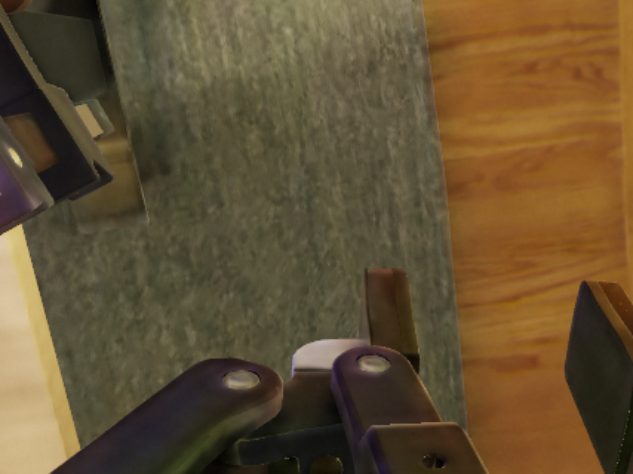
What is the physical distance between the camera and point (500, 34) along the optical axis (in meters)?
1.093

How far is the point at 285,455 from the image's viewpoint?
117mm

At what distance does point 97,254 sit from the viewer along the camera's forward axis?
109.1 cm

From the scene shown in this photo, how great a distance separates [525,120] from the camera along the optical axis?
44.02 inches

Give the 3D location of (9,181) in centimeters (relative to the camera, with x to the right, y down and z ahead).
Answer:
(-7.6, -1.3, 22.5)

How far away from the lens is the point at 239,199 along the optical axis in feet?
3.594

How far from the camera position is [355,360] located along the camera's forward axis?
0.406 ft

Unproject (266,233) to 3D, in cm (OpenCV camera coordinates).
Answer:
(-6.1, -0.3, 110.8)

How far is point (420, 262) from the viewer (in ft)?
3.729

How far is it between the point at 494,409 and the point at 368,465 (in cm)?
114.5

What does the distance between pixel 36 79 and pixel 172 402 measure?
0.230 m

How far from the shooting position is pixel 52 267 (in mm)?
1089

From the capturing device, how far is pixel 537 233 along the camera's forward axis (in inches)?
45.32

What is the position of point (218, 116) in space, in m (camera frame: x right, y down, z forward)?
(-0.115, -0.142, 1.072)

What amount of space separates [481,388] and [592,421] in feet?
3.503
